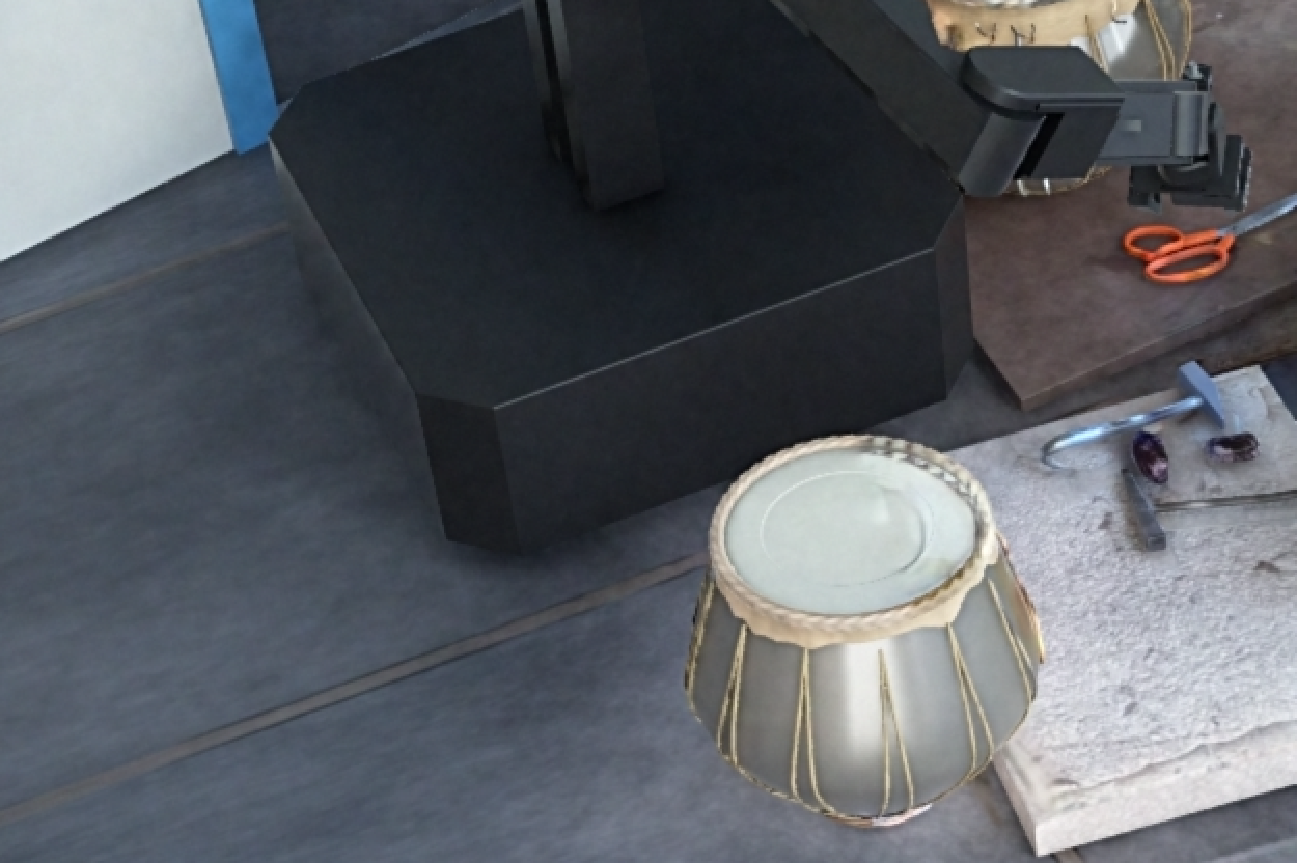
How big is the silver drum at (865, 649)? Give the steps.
Physical span ≈ 36.1 cm
Endpoints: (832, 821), (906, 442)
Apparent span = sqrt((906 - 832)^2 + (821 - 442)^2) = 386 px
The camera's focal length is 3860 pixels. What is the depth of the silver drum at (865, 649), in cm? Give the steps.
Distance = focal length * physical span / apparent span = 3860 * 36.1 / 386 = 361.0 cm
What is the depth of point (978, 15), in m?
4.045
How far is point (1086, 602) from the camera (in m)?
3.792
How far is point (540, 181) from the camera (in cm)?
407.7
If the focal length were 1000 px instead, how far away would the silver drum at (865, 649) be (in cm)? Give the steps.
Distance = focal length * physical span / apparent span = 1000 * 36.1 / 386 = 93.5 cm
